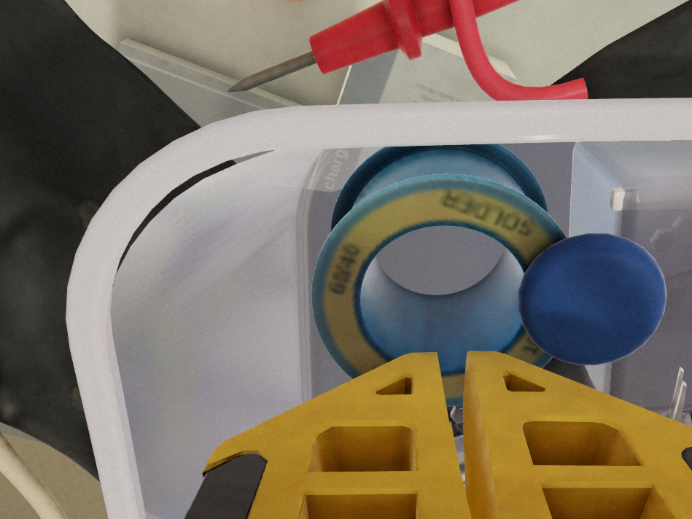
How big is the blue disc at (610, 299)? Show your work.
Real size ≈ 2.0 cm
Endpoints: (518, 299), (666, 299)
Size in the image = 666 - 518 = 148 px
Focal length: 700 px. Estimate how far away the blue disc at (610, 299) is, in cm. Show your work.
Distance = focal length · real size / size in the image = 700 · 2.0 / 148 = 9.5 cm
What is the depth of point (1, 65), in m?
0.112
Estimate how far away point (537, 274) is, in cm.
9.9
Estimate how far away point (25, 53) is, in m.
0.110
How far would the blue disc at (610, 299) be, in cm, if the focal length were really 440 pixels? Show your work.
Distance = focal length · real size / size in the image = 440 · 2.0 / 148 = 5.9 cm
